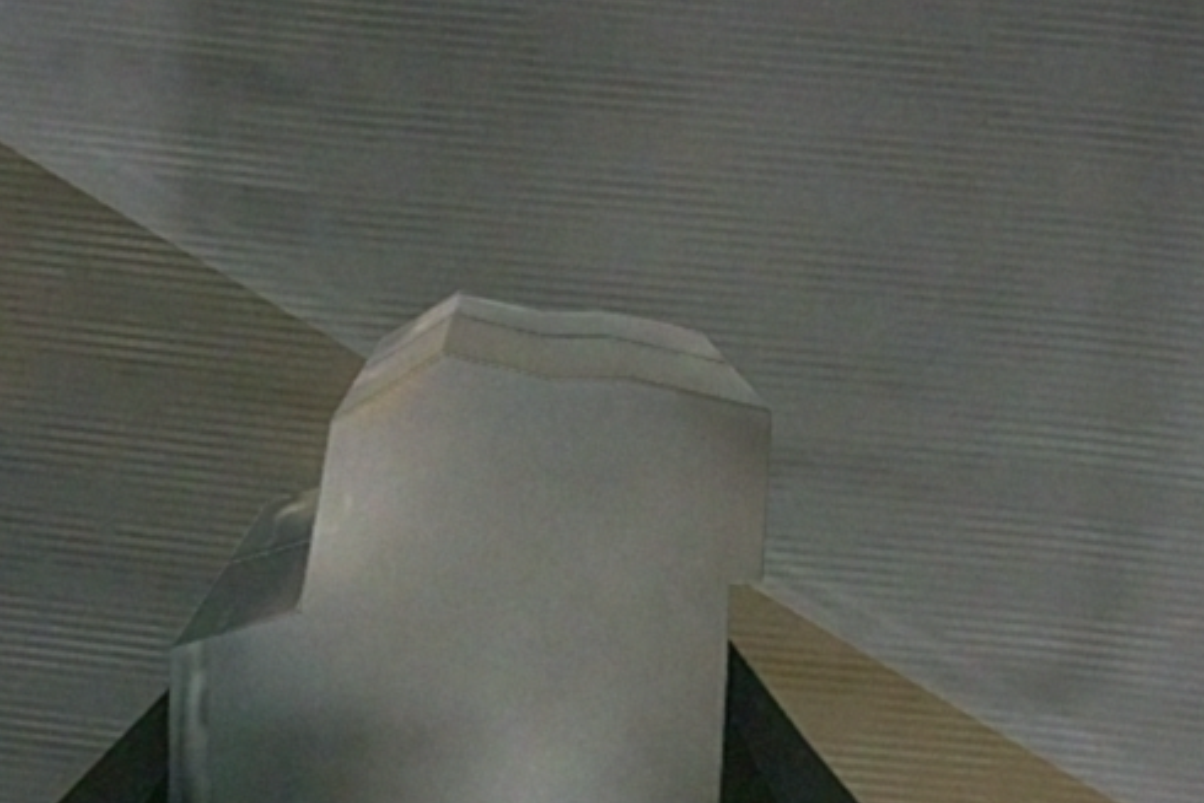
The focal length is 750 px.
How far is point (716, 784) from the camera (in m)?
0.071
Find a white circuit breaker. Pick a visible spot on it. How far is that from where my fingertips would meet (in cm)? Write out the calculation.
Where the fingertips would meet: pixel (469, 662), depth ≈ 9.6 cm
White circuit breaker: pixel (497, 769), depth ≈ 7.1 cm
Forward = object depth - fingertip depth = 7.1 - 9.6 = -2.5 cm
Right of the fingertips ≈ 0.4 cm
Down from the fingertips ≈ -0.1 cm
Distance = sqrt(forward^2 + right^2 + down^2) = sqrt((-2.5)^2 + 0.4^2 + (-0.1)^2) = 2.5 cm
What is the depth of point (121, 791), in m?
0.071
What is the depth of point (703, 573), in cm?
7.1
